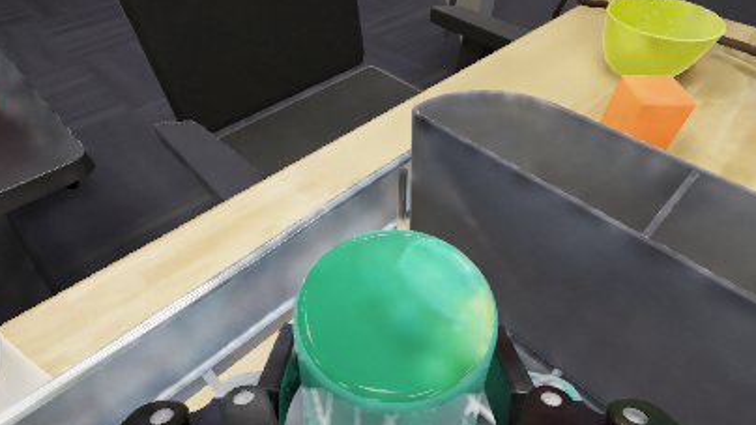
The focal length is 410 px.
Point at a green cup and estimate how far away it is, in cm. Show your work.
Location: (431, 313)
Endpoints: (298, 360), (489, 360)
Span in the image = 489 - 298 = 191 px
Actual span ≈ 5.0 cm
Depth = focal length * actual span / span in the image = 410 * 5.0 / 191 = 10.7 cm
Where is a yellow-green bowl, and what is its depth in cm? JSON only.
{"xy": [663, 27], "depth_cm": 50.1}
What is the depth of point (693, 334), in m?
0.130
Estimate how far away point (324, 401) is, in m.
0.112
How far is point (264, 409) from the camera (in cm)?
9.9
